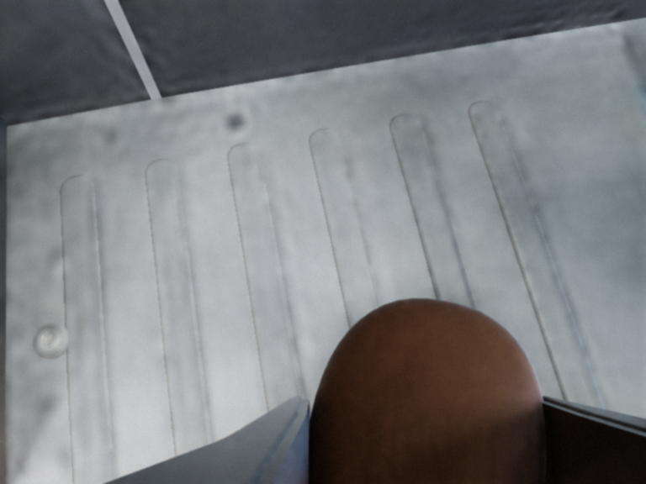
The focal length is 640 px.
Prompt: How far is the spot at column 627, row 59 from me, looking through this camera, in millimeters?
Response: About 149 mm.

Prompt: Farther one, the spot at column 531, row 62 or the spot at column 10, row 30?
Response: The spot at column 531, row 62 is the farther one.

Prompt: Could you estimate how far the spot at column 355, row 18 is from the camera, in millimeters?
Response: 135 mm or so.

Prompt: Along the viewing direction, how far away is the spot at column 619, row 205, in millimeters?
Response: Approximately 135 mm.

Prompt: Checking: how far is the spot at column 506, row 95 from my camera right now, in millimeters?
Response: It's 145 mm away.

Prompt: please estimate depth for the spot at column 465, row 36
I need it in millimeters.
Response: It's 147 mm away.

